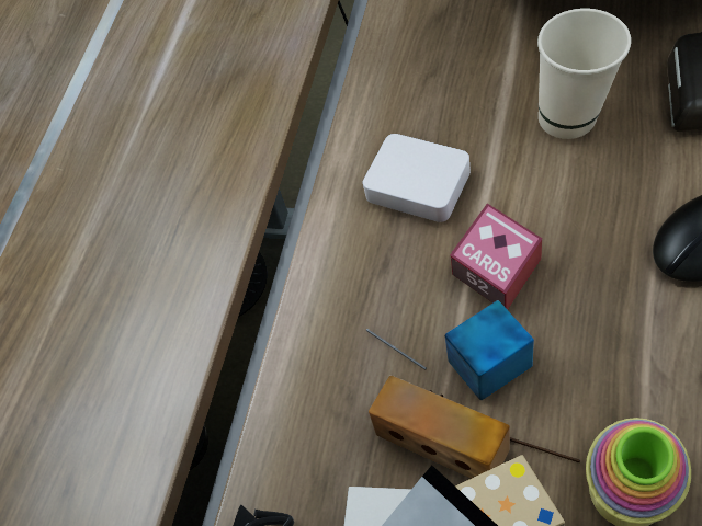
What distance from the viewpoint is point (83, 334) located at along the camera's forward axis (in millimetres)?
821

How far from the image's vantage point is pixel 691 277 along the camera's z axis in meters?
0.79

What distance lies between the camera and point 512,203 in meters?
0.88

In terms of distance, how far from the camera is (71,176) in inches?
36.79

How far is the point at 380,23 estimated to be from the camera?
1049 mm

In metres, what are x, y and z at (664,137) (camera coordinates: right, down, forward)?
(0.318, -0.128, 0.893)

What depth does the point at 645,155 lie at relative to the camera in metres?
0.88

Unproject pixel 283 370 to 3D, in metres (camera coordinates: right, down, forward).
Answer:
(-0.062, 0.100, 0.813)

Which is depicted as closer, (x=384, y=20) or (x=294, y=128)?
(x=294, y=128)

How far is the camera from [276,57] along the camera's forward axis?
0.99 metres

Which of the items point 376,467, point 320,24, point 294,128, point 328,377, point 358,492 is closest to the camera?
point 358,492

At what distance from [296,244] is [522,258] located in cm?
23.0

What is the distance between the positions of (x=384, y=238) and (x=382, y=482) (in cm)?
25.1

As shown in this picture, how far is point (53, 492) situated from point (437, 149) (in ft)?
1.59

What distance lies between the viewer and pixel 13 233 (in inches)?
35.55

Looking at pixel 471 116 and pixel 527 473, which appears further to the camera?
pixel 471 116

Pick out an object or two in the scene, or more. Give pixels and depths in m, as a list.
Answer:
- blue cube (486, 347): 0.737 m
- stacking toy (599, 506): 0.684 m
- white paper cup (582, 72): 0.819 m
- green toy cup (642, 454): 0.683 m
- small white box (437, 185): 0.870 m
- orange brown block (445, 424): 0.704 m

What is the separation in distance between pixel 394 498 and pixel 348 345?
0.607 feet
